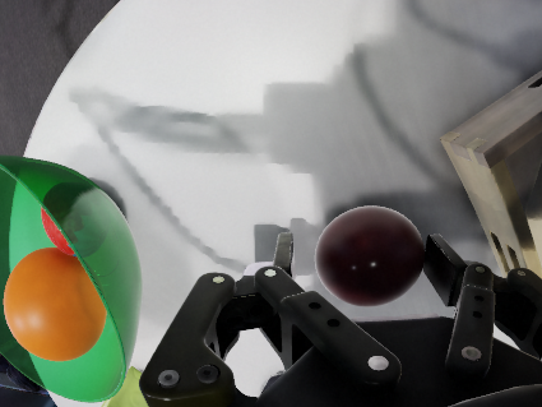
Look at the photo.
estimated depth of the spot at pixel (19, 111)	99.6 centimetres.
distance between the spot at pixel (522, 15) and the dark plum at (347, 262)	18.3 centimetres.
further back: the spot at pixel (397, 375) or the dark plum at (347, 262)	The dark plum at (347, 262).
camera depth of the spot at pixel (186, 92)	17.3 centimetres.
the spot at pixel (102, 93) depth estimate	17.8 centimetres.
